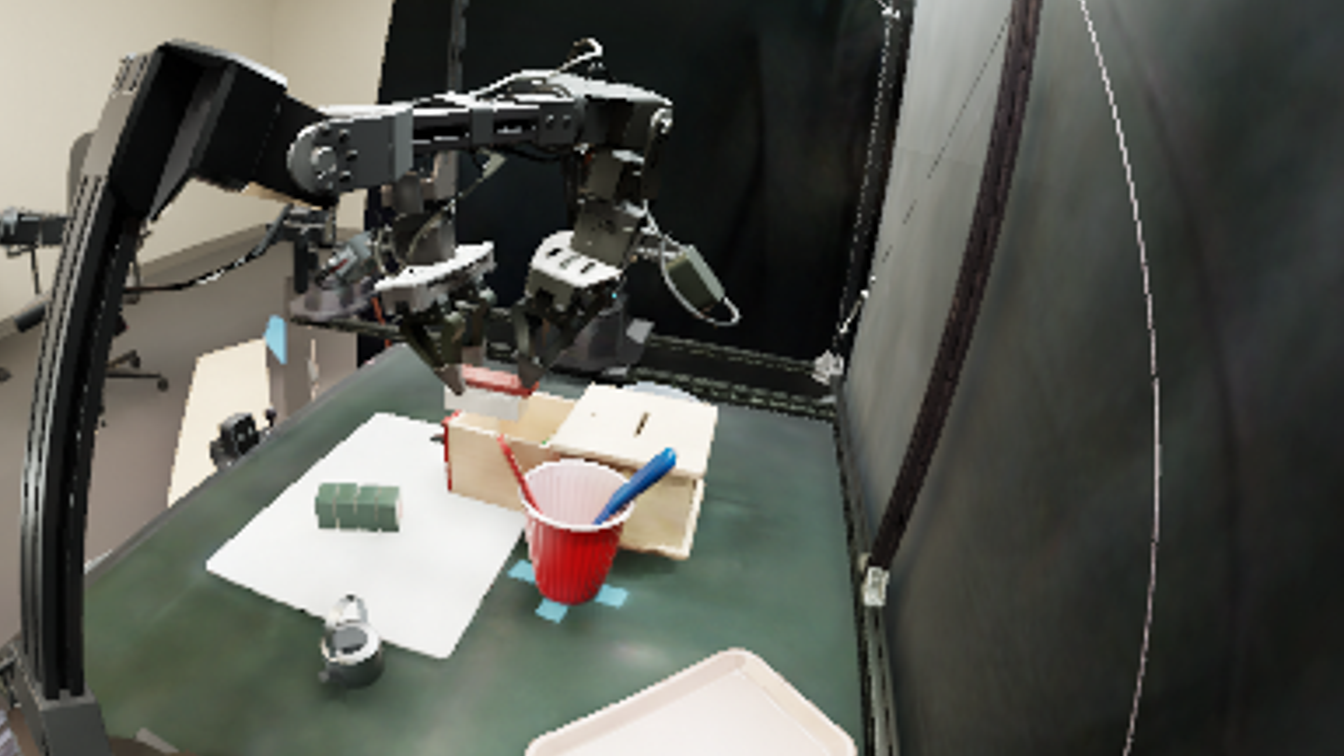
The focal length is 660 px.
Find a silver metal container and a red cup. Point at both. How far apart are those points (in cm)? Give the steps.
Silver metal container: at (358, 663), depth ~ 44.0 cm
Red cup: at (558, 547), depth ~ 53.2 cm
Gap across the image ~ 16.6 cm
Depth gap = 53.2 - 44.0 = 9.2 cm
Straight-line distance = sqrt(gap across the image**2 + depth gap**2) = sqrt(16.6**2 + 9.2**2) = 19.0 cm
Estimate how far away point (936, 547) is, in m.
0.536
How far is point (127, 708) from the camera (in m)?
0.368
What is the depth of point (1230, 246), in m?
0.199
